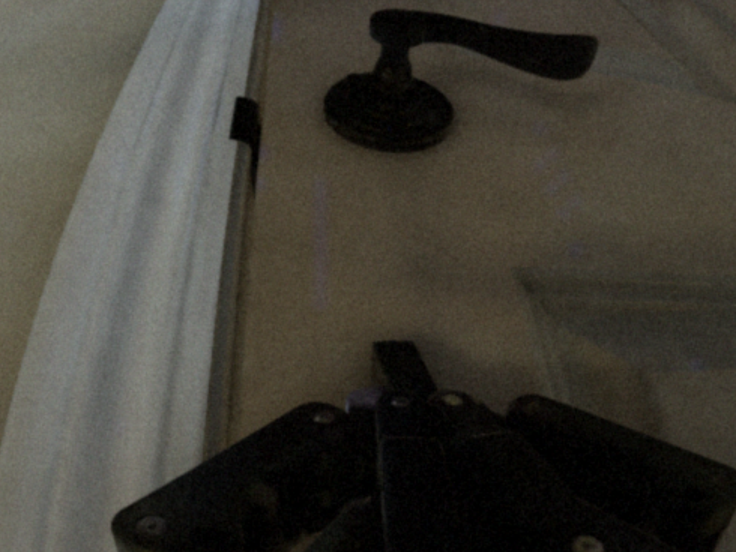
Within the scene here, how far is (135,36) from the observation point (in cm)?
32.2

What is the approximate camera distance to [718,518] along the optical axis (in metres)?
0.086

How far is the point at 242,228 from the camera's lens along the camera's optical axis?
0.719 ft

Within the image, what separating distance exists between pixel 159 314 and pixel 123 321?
0.042 feet

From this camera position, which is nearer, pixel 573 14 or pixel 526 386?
pixel 526 386

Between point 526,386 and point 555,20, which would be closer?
point 526,386

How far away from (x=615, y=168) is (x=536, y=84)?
7.8 cm

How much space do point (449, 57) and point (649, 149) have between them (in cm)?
12.9

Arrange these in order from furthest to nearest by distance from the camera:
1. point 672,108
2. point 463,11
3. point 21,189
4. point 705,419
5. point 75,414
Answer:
1. point 463,11
2. point 672,108
3. point 21,189
4. point 705,419
5. point 75,414

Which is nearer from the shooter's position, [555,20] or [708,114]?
[708,114]

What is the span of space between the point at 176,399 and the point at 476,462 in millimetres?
101

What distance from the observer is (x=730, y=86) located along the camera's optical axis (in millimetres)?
368

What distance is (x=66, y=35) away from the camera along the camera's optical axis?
327 mm

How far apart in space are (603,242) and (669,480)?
0.151 meters

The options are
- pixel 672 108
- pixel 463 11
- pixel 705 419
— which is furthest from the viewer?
pixel 463 11

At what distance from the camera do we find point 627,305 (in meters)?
0.217

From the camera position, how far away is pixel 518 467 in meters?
0.094

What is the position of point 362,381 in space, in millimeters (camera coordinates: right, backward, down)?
(-2, -176, 34)

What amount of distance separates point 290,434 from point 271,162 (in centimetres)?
15.7

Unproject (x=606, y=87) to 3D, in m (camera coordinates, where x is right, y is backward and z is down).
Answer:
(0.154, -0.321, -0.122)

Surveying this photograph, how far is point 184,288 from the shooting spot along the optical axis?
0.612 feet

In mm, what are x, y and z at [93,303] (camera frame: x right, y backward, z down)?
(-94, -173, 8)

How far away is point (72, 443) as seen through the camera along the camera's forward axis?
0.141 metres
